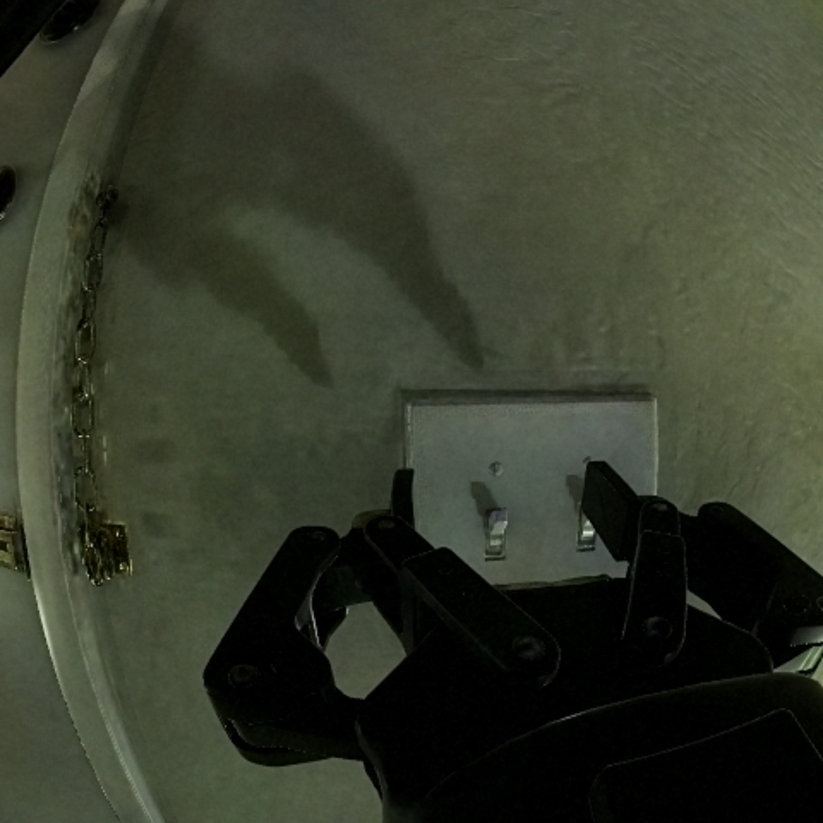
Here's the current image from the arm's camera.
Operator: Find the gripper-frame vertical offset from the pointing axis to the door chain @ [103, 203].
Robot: up by 13.0 cm
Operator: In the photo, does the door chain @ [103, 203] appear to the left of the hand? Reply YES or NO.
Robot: YES
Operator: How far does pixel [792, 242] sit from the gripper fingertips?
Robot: 26.9 cm
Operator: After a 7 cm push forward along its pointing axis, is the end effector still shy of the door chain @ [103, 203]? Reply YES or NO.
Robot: NO
